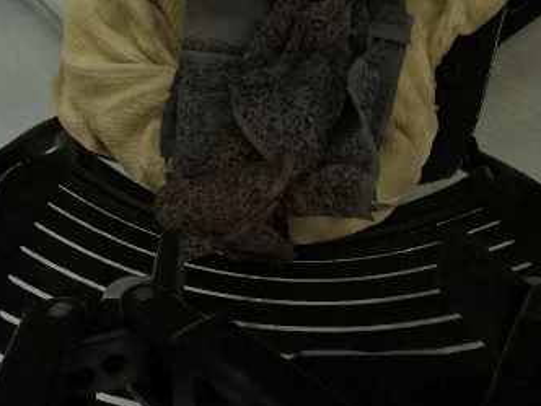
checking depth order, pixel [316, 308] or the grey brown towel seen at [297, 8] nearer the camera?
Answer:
The closer one is the grey brown towel seen at [297, 8].
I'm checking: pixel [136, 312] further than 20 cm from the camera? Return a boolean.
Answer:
false
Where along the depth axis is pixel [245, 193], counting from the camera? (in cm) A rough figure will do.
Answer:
I'd say 32 cm.
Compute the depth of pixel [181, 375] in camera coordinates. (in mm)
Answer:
I'd estimate 92 mm.
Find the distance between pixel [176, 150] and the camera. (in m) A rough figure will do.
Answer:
Approximately 0.36 m.
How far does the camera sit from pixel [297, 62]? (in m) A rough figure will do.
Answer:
That's 0.32 m.
